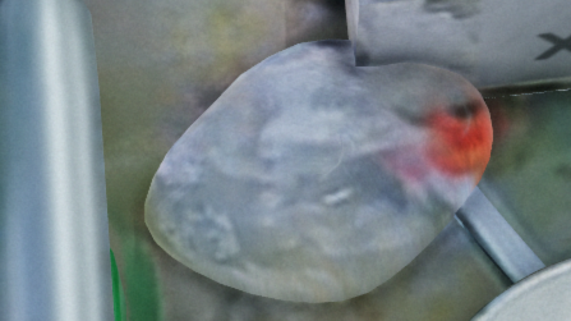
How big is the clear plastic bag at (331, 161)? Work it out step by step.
Real size ~ 7.5 cm
Edges: (214, 279), (429, 65)
Size in pixels = sqrt((429 - 214)**2 + (279 - 65)**2) = 303 px
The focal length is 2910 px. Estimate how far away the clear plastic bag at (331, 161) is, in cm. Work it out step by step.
Depth = focal length * real size / size in pixels = 2910 * 7.5 / 303 = 72.0 cm
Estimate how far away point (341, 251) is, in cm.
70.8
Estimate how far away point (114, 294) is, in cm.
69.9
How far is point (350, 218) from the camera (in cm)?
70.4
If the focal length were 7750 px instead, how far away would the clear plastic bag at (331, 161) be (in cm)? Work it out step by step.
Depth = focal length * real size / size in pixels = 7750 * 7.5 / 303 = 191.8 cm
